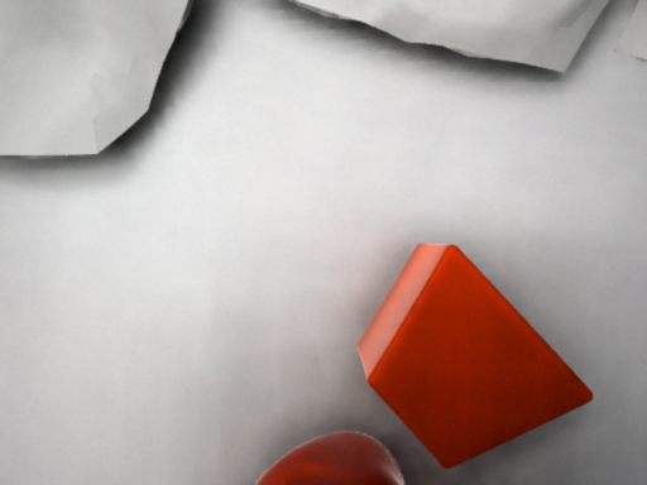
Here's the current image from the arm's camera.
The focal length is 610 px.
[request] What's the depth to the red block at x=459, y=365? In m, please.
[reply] About 0.119 m
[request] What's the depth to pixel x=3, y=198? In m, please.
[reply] About 0.160 m
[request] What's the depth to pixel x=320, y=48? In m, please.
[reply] About 0.159 m
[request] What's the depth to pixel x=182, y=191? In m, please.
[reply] About 0.160 m
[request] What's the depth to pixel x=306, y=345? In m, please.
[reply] About 0.160 m
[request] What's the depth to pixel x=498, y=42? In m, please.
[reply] About 0.141 m
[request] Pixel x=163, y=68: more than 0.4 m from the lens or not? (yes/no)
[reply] No
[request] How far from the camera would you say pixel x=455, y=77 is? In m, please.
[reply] About 0.158 m
